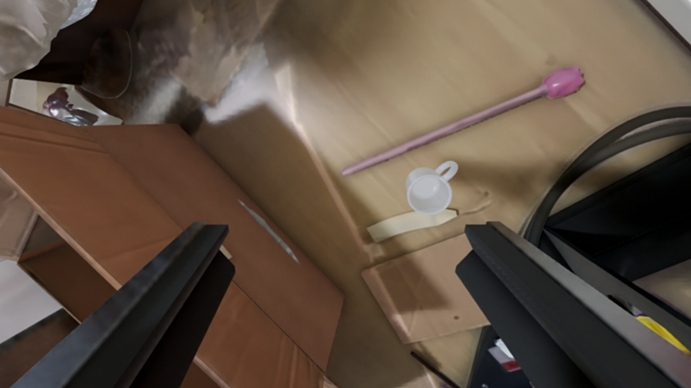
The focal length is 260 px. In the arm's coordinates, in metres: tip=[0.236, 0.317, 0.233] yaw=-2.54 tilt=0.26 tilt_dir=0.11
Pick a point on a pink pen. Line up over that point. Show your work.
Pink pen: pixel (559, 87)
Going straight down, the gripper lands at: (370, 164)
Gap right in the image ≈ 0.141 m
Gap up in the image ≈ 0.066 m
Image right, in the arm's axes = (cos(yaw), sin(yaw)) = (cos(-2.54), sin(-2.54)) = (-0.824, -0.566)
Image up, in the arm's axes = (-sin(yaw), cos(yaw)) = (0.566, -0.824)
Move = gap right * image right + gap up * image up = 0.141 * (-0.824, -0.566) + 0.066 * (0.566, -0.824) = (-0.079, -0.134) m
Target = tip + move = (0.236, 0.317) + (-0.079, -0.134) = (0.157, 0.183) m
Length of the move = sqrt((-0.079)^2 + (-0.134)^2) = 0.156 m
Lined up before the move (within 0.02 m)? 0.156 >= 0.02, so no
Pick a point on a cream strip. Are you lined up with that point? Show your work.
Cream strip: pixel (418, 221)
Going straight down, the gripper lands at: (370, 164)
Gap right in the image ≈ 0.051 m
Gap up in the image ≈ -0.058 m
Image right, in the arm's axes = (cos(yaw), sin(yaw)) = (cos(-2.54), sin(-2.54)) = (-0.824, -0.566)
Image up, in the arm's axes = (-sin(yaw), cos(yaw)) = (0.566, -0.824)
Move = gap right * image right + gap up * image up = 0.051 * (-0.824, -0.566) + (-0.058) * (0.566, -0.824) = (-0.075, 0.019) m
Target = tip + move = (0.236, 0.317) + (-0.075, 0.019) = (0.161, 0.336) m
Length of the move = sqrt((-0.075)^2 + 0.019^2) = 0.077 m
Lined up (within 0.02 m)? 0.077 >= 0.02, so no
